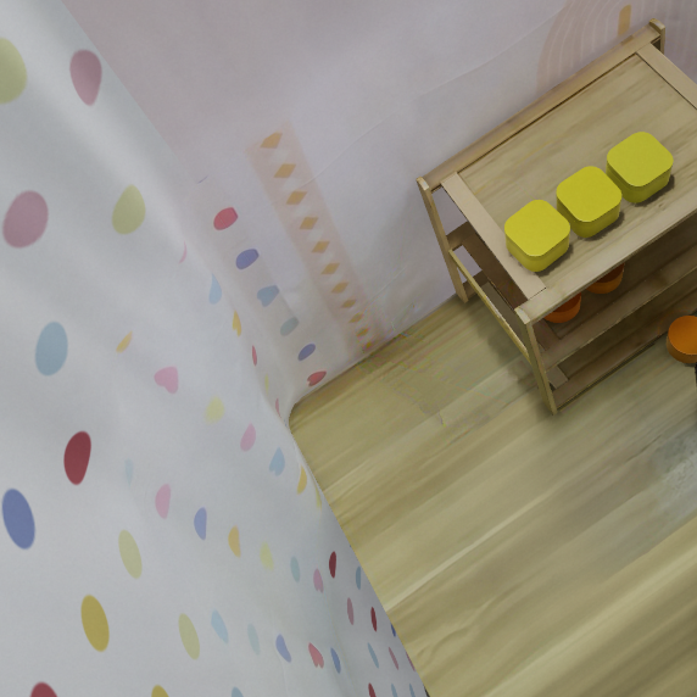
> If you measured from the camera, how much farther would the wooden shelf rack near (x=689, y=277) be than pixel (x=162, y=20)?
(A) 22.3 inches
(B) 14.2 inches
A
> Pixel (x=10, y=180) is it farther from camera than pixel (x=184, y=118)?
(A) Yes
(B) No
B
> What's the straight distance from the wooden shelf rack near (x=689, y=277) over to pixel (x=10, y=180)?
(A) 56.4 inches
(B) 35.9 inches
B
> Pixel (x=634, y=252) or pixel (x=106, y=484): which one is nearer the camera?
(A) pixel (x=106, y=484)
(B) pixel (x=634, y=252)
A
